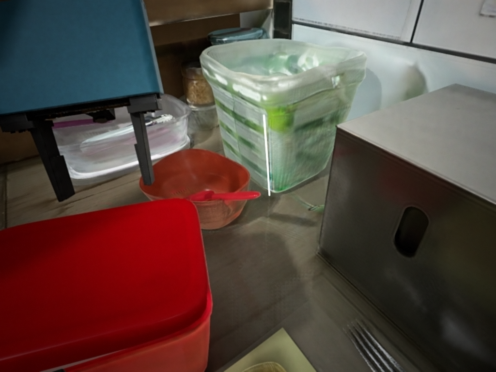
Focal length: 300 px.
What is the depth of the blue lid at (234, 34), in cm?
57.8
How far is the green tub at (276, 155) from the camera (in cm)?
43.0
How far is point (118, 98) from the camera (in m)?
0.266
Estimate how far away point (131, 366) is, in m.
0.179
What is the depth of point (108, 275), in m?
0.200
